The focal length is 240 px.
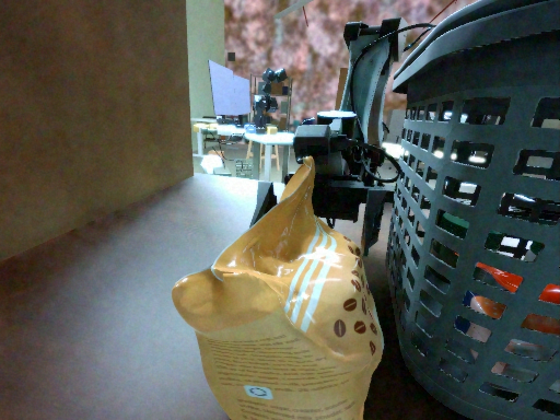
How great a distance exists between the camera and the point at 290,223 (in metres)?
0.202

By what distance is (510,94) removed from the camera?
116 millimetres

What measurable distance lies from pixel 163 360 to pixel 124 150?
1.543ft

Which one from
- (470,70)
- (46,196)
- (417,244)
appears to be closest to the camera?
(470,70)

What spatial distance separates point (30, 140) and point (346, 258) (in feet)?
1.577

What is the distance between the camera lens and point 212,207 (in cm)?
59.0

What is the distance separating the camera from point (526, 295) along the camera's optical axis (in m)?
0.137

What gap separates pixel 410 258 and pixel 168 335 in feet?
0.831

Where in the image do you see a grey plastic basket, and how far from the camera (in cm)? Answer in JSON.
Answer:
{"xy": [471, 44], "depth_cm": 11.1}

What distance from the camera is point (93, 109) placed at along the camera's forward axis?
45.0 cm

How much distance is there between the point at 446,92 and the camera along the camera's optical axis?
0.536 feet

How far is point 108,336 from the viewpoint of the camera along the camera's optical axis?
0.250 meters

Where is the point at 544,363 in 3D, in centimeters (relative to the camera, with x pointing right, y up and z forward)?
(16.5, -9.6, 15.1)

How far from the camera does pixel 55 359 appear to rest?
0.225 m

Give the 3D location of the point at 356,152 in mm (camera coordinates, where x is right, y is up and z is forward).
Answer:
(133, 100, 422)

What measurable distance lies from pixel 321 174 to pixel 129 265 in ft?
1.017

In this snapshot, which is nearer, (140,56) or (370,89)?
(370,89)

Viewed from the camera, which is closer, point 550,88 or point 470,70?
point 550,88
